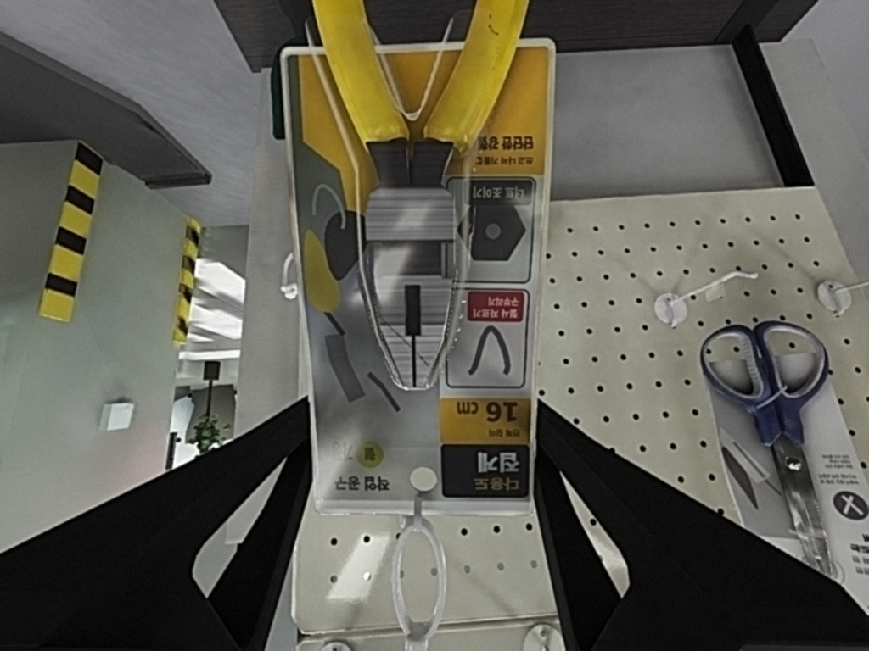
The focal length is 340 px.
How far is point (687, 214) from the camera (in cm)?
37.9
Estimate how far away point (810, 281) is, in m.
0.359
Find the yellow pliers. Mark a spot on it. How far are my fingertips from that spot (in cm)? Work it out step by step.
Where the fingertips would meet: pixel (423, 408), depth: about 11.7 cm
Yellow pliers: pixel (457, 315), depth: about 9.6 cm
Ahead = object depth - fingertip depth = 9.6 - 11.7 = -2.1 cm
Right of the fingertips: about 1.0 cm
Down from the fingertips: about -3.1 cm
Distance = sqrt(ahead^2 + right^2 + down^2) = sqrt((-2.1)^2 + 1.0^2 + (-3.1)^2) = 3.9 cm
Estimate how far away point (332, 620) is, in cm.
28.5
